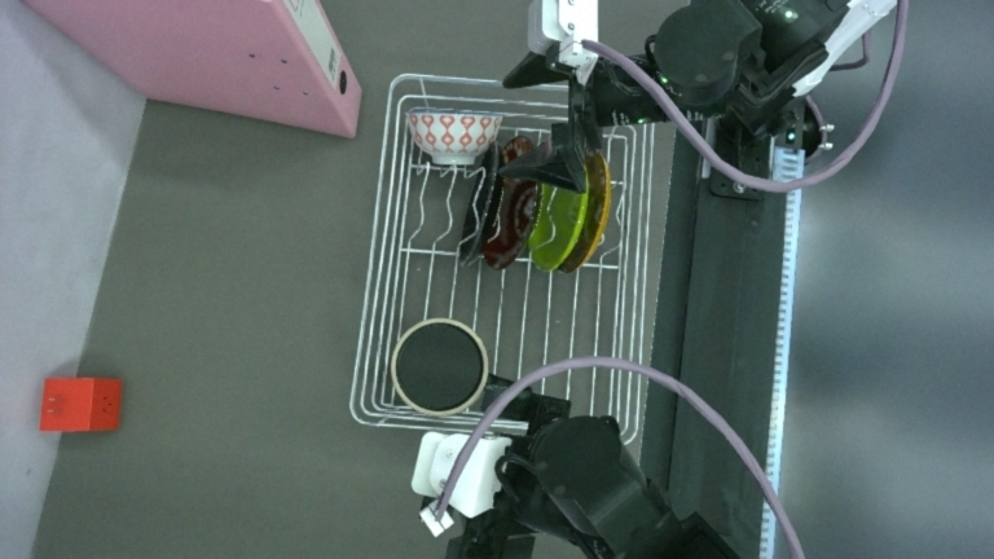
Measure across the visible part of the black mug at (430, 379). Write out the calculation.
Physical span: about 10.1 cm
Edge pixels: (403, 401), (481, 340)
Span in pixels = sqrt((481 - 403)^2 + (401 - 340)^2) = 99 px
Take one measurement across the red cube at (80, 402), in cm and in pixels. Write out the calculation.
Physical span: about 6.0 cm
Edge pixels: (80, 378), (80, 430)
Span in pixels = 430 - 378 = 52 px
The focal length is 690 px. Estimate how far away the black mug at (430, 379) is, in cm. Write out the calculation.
Distance from the camera = focal length * physical span / span in pixels = 690 * 10.1 / 99 = 70.4 cm
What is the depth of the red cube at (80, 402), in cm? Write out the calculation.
Distance from the camera = focal length * physical span / span in pixels = 690 * 6.0 / 52 = 79.6 cm
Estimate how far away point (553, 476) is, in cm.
41.9
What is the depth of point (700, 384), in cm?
83.8
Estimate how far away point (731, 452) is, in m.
0.823
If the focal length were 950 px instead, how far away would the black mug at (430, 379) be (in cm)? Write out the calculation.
Distance from the camera = focal length * physical span / span in pixels = 950 * 10.1 / 99 = 96.9 cm
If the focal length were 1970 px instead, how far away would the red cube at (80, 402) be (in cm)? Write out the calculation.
Distance from the camera = focal length * physical span / span in pixels = 1970 * 6.0 / 52 = 227.3 cm
